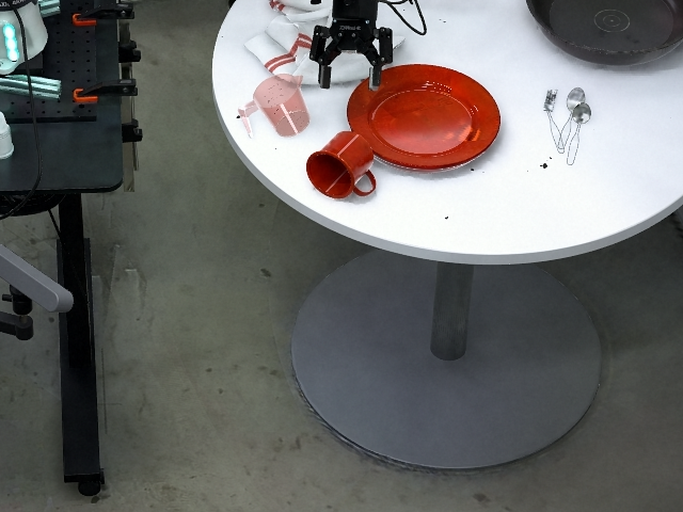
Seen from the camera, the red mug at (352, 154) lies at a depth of 4.4m.
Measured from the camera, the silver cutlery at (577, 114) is 4.6m away.
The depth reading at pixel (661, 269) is 5.4m.
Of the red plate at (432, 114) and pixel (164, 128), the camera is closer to the red plate at (432, 114).
